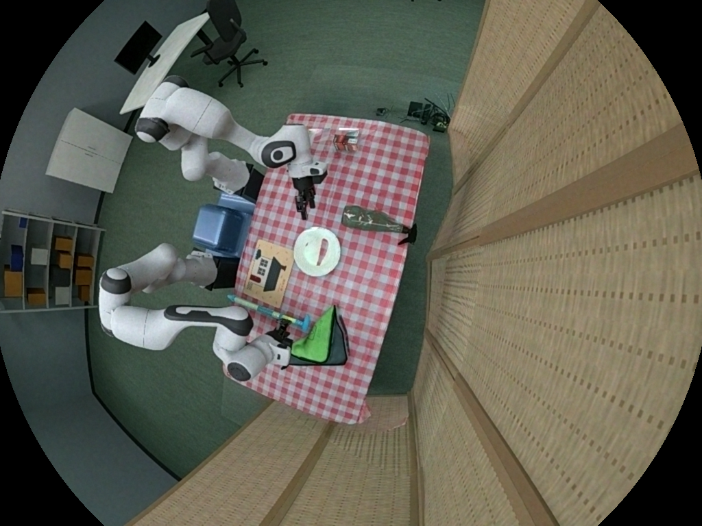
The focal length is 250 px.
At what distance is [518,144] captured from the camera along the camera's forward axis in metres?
0.603

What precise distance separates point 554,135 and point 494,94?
66.6 centimetres

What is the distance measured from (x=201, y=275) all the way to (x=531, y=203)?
4.105 feet

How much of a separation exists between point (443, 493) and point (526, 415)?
0.406 m

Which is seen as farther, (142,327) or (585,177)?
(142,327)

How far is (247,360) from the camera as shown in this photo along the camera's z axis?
0.598 meters

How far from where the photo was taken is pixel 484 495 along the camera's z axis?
28.4cm

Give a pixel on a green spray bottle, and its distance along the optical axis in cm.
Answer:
(360, 216), 91.9 cm

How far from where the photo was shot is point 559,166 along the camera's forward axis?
0.339 meters

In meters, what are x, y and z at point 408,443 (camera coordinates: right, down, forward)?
(0.284, 0.896, 0.985)

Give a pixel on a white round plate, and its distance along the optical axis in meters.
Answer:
[306, 261], 1.039 meters

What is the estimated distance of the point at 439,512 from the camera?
40.2 cm

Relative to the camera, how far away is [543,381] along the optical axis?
0.297m

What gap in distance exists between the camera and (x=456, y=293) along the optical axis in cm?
97.8

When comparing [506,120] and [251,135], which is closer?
[251,135]

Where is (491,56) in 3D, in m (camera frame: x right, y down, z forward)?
(0.625, -0.922, 0.708)

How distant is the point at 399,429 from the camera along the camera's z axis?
113.0 centimetres

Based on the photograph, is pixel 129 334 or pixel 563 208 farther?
pixel 129 334

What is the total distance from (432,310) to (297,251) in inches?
36.35
